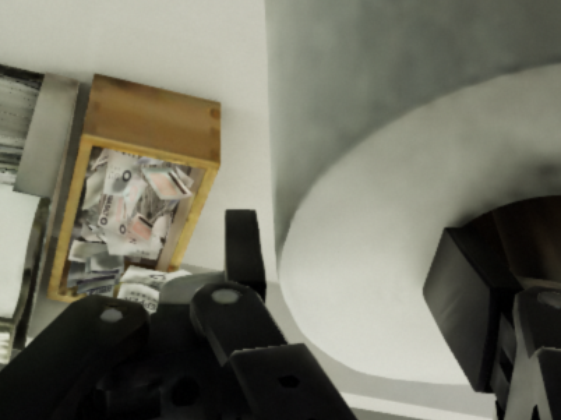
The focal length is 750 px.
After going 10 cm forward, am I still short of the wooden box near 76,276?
Yes
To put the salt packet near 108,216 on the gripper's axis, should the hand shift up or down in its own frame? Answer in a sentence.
Move down.
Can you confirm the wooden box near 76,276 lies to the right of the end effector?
No
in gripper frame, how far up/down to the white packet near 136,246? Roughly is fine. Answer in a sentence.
It's 16 cm down in the gripper's frame.
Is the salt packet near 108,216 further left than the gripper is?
Yes
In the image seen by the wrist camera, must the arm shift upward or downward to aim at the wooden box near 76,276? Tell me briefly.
Down, in its own frame.
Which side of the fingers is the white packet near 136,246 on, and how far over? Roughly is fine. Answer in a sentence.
My estimate is 9 cm to the left.
